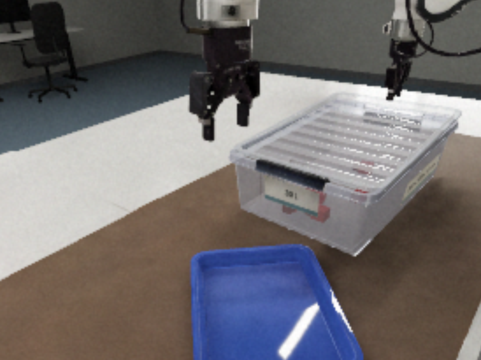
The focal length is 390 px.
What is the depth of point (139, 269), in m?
0.87
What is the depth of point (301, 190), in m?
0.88
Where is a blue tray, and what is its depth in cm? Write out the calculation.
Pixel: (241, 332)
Edge pixels: (191, 320), (340, 307)
Apparent size = sqrt((340 - 191)^2 + (320 - 307)^2) = 150 px
Physical size ≈ 26.9 cm
Distance from the camera = focal length * physical size / apparent size = 390 * 26.9 / 150 = 69.9 cm
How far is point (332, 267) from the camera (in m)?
0.85
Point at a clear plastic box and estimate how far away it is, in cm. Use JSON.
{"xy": [341, 216], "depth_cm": 83.8}
